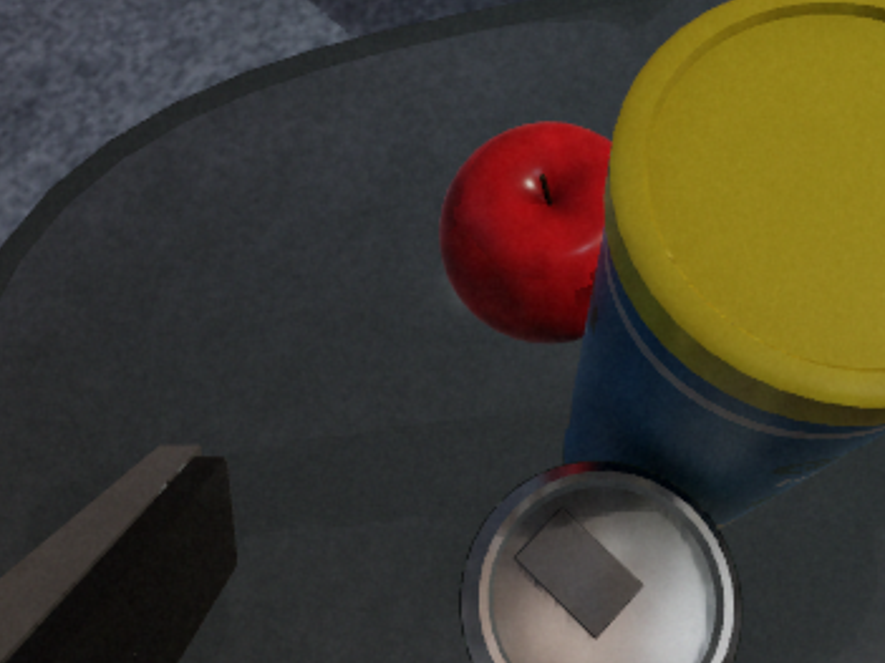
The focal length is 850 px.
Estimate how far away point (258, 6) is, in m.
0.84
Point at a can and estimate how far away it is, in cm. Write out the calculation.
Location: (624, 661)
Endpoints: (459, 607), (743, 607)
Span in the image = 743 - 459 = 284 px
Physical span ≈ 5.6 cm
Distance from the camera = focal length * physical span / span in the image = 850 * 5.6 / 284 = 16.8 cm
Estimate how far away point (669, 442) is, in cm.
16.2
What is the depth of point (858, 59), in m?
0.13
